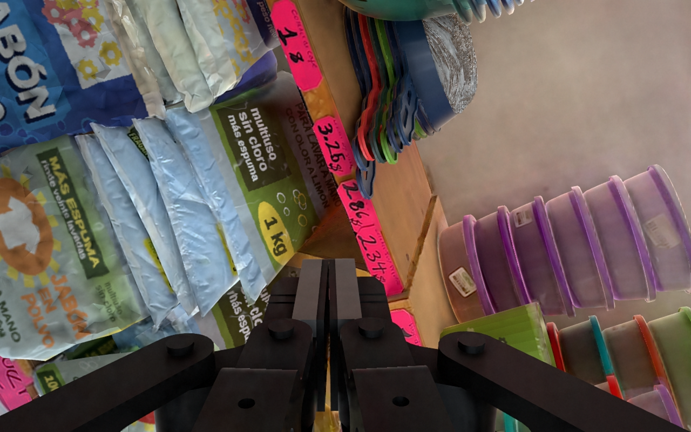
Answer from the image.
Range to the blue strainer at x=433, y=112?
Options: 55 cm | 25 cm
55 cm
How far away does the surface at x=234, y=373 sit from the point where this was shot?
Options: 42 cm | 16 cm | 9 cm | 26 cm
9 cm
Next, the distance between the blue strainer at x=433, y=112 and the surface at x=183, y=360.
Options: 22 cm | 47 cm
47 cm
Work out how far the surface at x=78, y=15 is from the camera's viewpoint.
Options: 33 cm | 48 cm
48 cm
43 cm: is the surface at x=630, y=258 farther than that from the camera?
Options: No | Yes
Yes
